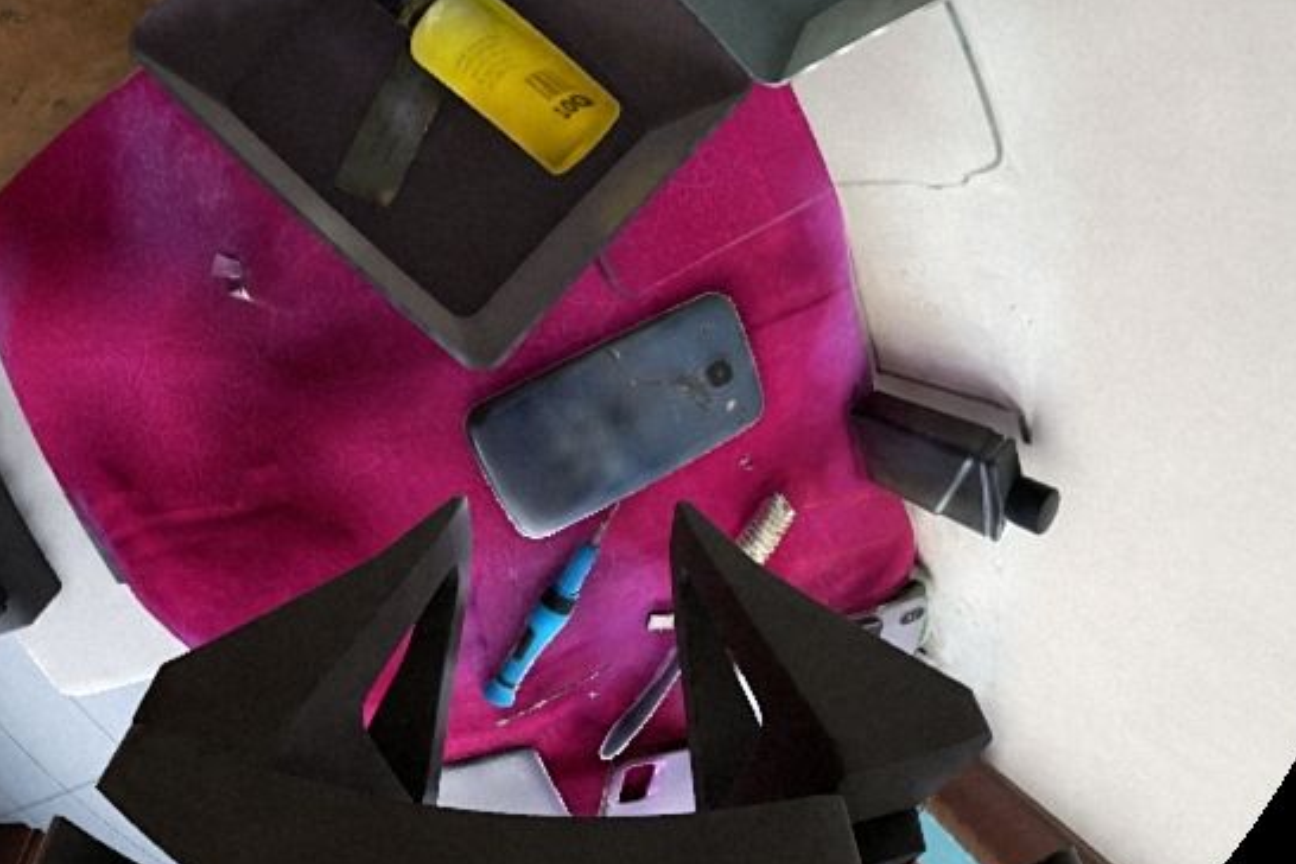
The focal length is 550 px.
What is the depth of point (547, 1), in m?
0.178
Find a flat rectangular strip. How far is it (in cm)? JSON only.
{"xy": [385, 155], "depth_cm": 17.9}
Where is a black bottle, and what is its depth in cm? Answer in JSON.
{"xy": [910, 466], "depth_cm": 23.4}
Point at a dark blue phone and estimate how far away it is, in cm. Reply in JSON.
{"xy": [675, 385], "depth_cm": 22.8}
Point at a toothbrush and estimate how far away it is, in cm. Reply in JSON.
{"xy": [665, 677], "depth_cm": 25.7}
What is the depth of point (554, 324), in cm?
21.9
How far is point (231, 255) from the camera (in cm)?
17.6
